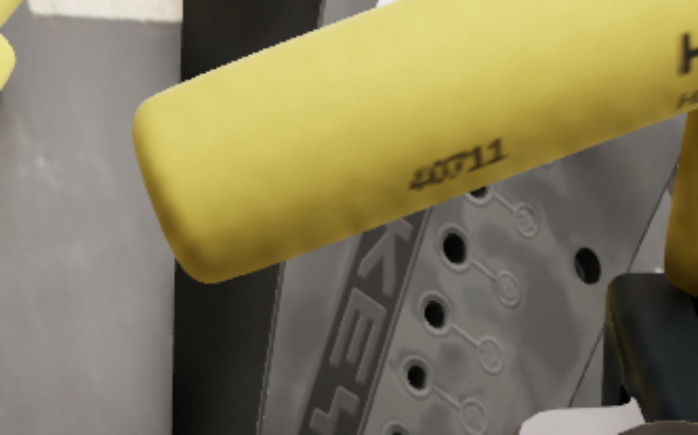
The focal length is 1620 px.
[request] How much distance lies between point [505, 120] and point [598, 330], point to point in cm?
[reply] Best guess: 27.3 centimetres.
[request] Any idea how far point [177, 383] is from point [5, 70] in cm?
[reply] Straight line: 7.3 centimetres.
[request] Looking at this photo, what's the depth of point [5, 70] in cm?
[reply] Roughly 32.5 centimetres from the viewpoint.
[request] In terms of distance to the camera, which is greater: point [505, 120] or point [598, 330]?
[reply] The farther one is point [598, 330].
[request] How far from the camera would you say point [249, 314] is in cm?
[reply] It's roughly 33.3 centimetres from the lens.
